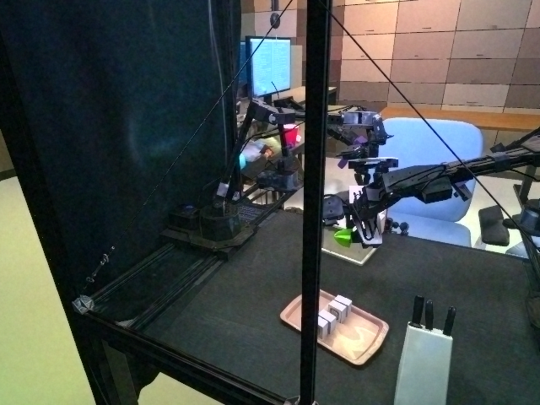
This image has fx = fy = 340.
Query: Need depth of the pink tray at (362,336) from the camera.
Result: 0.747 metres
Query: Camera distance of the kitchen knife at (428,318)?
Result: 0.590 metres
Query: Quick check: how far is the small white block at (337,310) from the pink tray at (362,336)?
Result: 0.075 metres
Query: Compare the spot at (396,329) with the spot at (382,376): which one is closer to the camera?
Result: The spot at (382,376)
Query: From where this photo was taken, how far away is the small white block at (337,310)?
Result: 0.775 metres
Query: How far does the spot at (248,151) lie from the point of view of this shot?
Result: 1.856 metres
